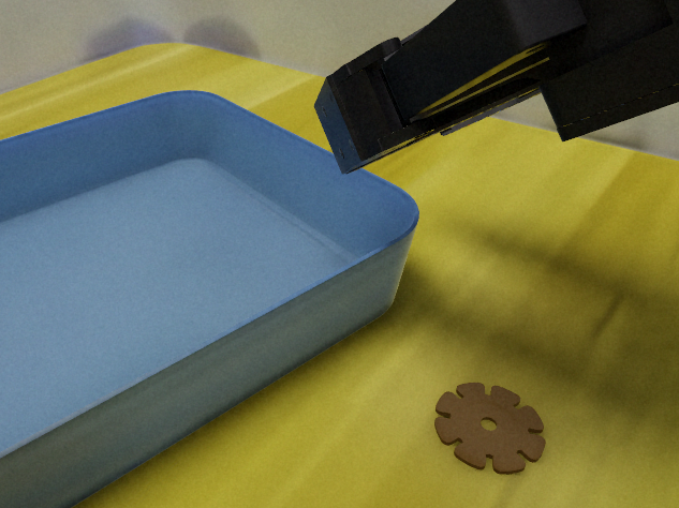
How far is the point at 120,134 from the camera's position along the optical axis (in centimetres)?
30.8

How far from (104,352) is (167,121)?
15.3 cm

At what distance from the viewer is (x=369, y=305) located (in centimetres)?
22.4

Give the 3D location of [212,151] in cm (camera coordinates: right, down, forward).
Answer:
(-7.1, -5.7, 33.0)

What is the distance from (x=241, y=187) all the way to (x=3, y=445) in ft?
0.551

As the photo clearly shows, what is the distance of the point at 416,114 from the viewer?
15.2cm

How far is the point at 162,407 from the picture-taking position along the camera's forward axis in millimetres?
171

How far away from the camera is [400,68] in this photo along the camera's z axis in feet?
0.485

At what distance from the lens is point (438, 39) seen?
13.0 cm

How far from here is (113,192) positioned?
306mm

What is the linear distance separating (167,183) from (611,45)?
0.807 ft

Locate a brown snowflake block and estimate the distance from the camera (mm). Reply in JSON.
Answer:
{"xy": [512, 443], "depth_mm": 193}

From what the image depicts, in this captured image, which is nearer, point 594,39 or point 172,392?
point 594,39

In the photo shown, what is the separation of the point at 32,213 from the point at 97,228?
0.131ft

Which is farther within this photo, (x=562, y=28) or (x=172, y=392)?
(x=172, y=392)

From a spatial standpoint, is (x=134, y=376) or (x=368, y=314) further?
(x=368, y=314)

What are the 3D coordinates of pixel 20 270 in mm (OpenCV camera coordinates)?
(-139, 8, 253)

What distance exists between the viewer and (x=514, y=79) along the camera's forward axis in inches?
5.94
